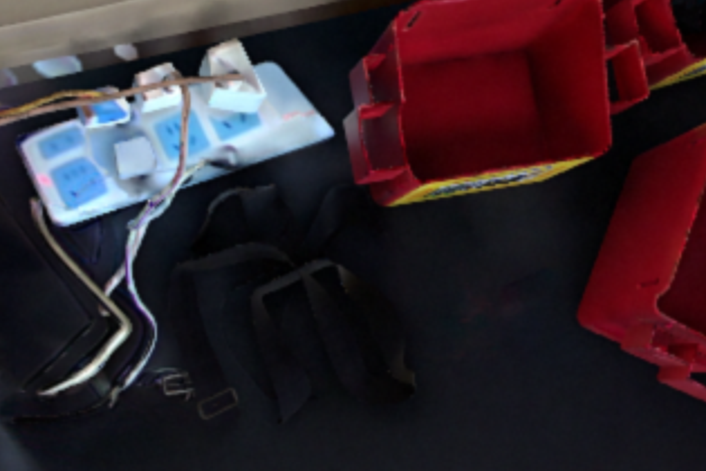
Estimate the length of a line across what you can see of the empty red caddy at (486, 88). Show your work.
Actual span ≈ 21.7 cm
Edge pixels: (354, 111), (642, 63)
Span in the image = sqrt((642 - 354)^2 + (111 - 63)^2) = 292 px
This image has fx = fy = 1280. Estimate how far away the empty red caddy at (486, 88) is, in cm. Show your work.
Depth = focal length * actual span / span in the image = 1280 * 21.7 / 292 = 95.1 cm
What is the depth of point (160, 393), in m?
0.955
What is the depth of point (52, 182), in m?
0.945
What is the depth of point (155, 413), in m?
0.953
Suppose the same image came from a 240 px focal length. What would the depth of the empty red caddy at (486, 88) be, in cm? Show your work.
Depth = focal length * actual span / span in the image = 240 * 21.7 / 292 = 17.8 cm
